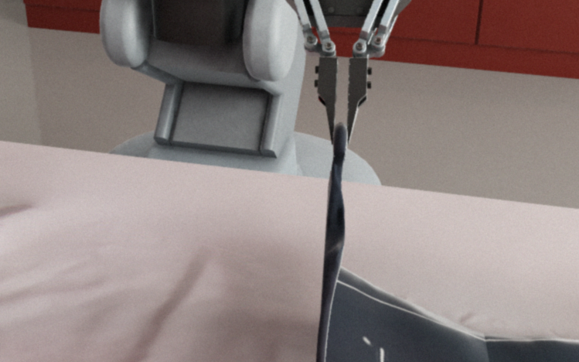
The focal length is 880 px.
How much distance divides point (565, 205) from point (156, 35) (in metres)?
1.150

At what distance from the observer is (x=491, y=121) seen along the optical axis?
2415 millimetres

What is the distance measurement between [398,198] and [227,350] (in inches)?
12.96

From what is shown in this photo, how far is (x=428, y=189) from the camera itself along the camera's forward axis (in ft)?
6.831

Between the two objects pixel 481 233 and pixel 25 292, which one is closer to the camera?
pixel 25 292

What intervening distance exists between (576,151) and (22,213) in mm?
1641

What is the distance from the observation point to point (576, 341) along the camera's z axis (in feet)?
2.639

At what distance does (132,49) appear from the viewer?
1284 millimetres

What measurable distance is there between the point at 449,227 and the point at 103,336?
1.300ft

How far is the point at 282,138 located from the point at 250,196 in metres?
0.471

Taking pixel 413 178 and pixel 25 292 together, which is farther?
pixel 413 178

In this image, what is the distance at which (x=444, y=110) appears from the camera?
2.471 metres

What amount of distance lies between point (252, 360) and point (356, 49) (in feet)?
1.033

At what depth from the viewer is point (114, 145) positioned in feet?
7.390

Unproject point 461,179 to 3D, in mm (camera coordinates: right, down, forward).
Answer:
(414, -3, 2124)

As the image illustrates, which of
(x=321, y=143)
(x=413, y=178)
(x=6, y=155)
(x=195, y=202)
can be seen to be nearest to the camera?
(x=195, y=202)

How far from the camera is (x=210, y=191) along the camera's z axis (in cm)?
104.0

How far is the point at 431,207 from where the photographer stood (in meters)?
1.017

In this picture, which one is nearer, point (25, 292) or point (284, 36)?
point (25, 292)

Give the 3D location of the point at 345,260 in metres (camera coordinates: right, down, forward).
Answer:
(0.058, 0.082, 0.919)

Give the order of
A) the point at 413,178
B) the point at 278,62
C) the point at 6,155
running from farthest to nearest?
the point at 413,178
the point at 278,62
the point at 6,155

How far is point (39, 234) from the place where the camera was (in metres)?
0.955

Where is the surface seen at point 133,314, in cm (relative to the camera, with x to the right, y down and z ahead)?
(-14.7, 12.6, 83.7)
